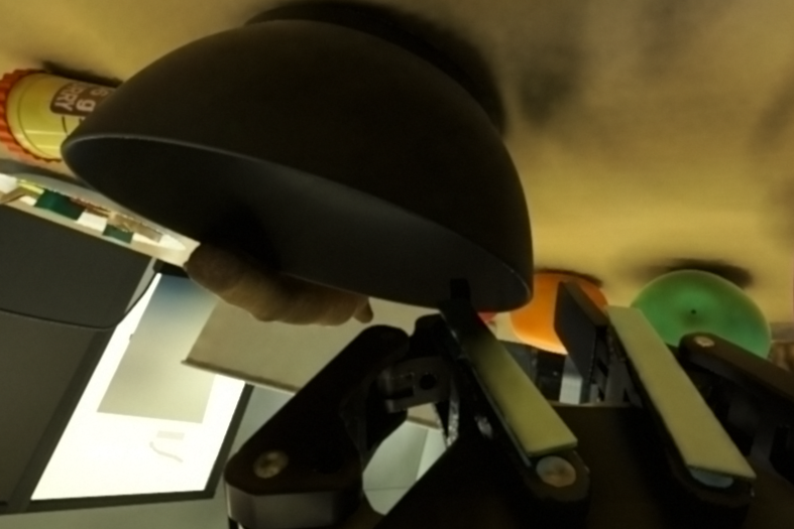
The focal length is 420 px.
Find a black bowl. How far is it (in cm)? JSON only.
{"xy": [217, 147], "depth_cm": 8.9}
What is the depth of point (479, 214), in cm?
11.1
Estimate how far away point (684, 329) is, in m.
0.229
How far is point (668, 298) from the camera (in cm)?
24.0
